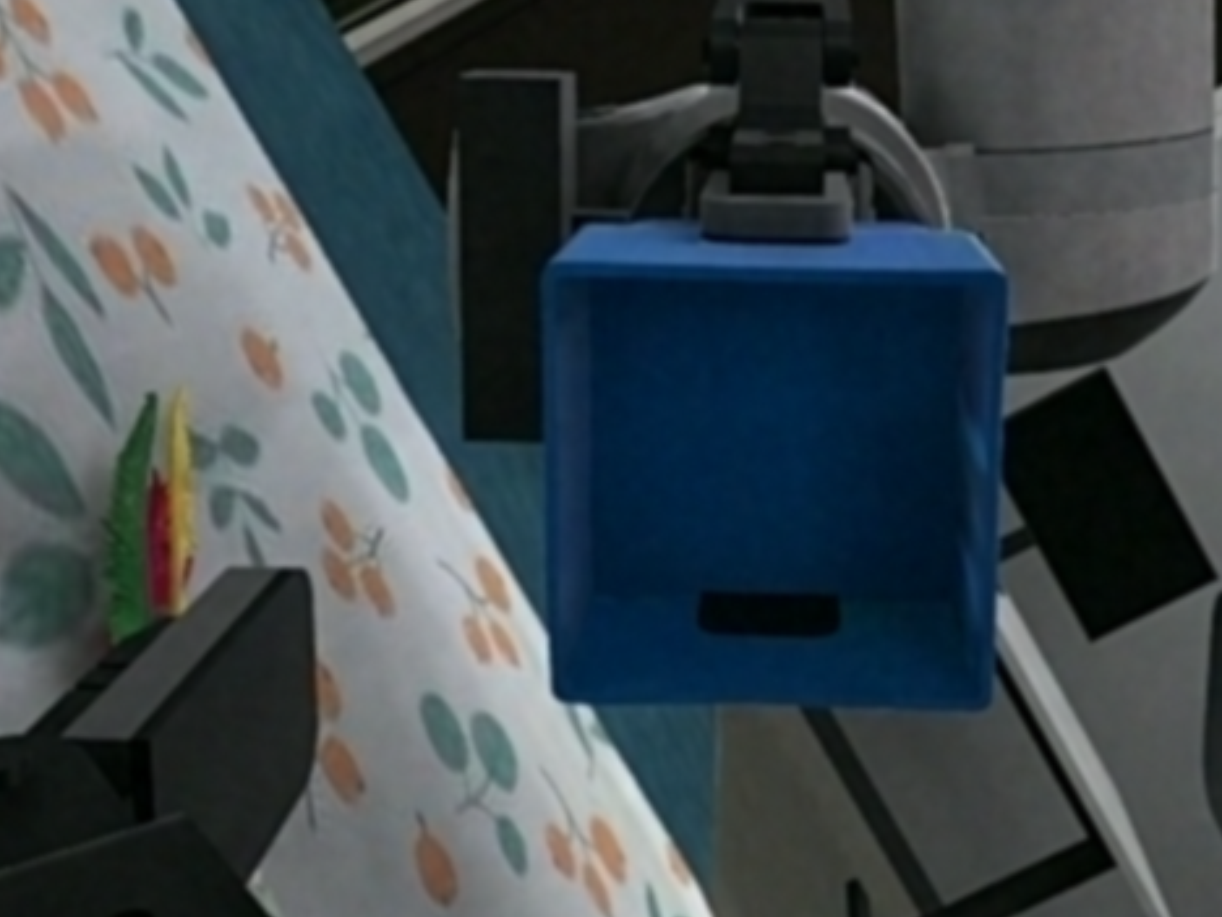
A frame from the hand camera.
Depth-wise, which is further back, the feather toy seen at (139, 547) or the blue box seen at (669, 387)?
The feather toy.

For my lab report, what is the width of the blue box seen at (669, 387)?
Approx. 6.1 cm.

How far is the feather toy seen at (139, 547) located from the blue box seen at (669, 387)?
Approx. 21.0 cm.

